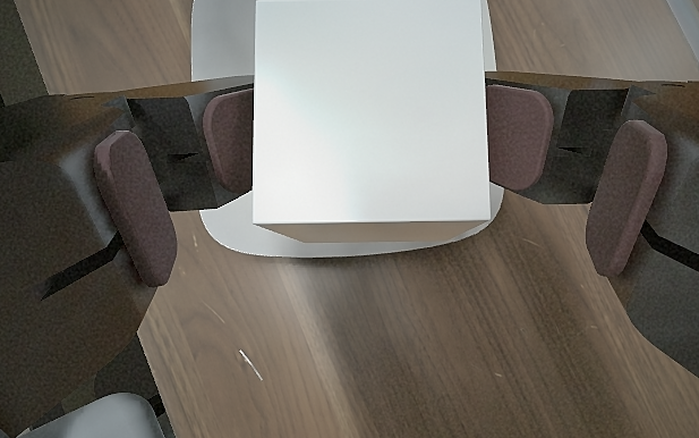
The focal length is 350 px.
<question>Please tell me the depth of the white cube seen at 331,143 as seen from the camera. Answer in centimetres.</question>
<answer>Roughly 10.0 centimetres</answer>
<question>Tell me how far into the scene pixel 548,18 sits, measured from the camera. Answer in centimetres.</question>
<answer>Roughly 26.4 centimetres</answer>
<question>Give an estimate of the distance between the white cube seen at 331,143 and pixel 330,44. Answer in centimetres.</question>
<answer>Roughly 2.9 centimetres</answer>
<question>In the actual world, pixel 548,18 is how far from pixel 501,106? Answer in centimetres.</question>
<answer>Roughly 22.2 centimetres</answer>
